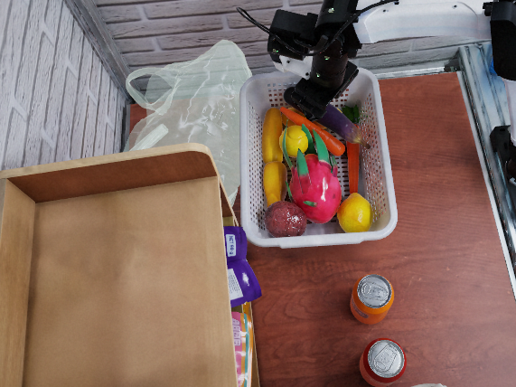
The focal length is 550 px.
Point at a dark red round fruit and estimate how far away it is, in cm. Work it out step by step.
Position in the image: (282, 221)
Edges: (263, 220), (306, 217)
Size in the image = sqrt((306 - 263)^2 + (220 - 217)^2) = 43 px
Actual size: about 7.5 cm
Distance from the camera = focal length * actual size / size in the image = 550 * 7.5 / 43 = 95.9 cm
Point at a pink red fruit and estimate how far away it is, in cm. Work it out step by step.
Position in the image: (314, 196)
Edges: (304, 124), (318, 223)
Size in the image = sqrt((318 - 304)^2 + (223 - 124)^2) = 100 px
Actual size: about 19.0 cm
Distance from the camera = focal length * actual size / size in the image = 550 * 19.0 / 100 = 104.5 cm
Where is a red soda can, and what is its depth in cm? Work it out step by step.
Position in the image: (386, 371)
Edges: (366, 346), (398, 378)
Size in the image = sqrt((398 - 366)^2 + (378 - 346)^2) = 45 px
Actual size: about 6.5 cm
Distance from the camera = focal length * actual size / size in the image = 550 * 6.5 / 45 = 79.4 cm
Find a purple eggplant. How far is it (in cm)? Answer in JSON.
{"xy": [340, 121], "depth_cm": 103.1}
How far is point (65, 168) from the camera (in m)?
0.672
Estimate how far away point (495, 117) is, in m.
1.118
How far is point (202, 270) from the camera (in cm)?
68.5
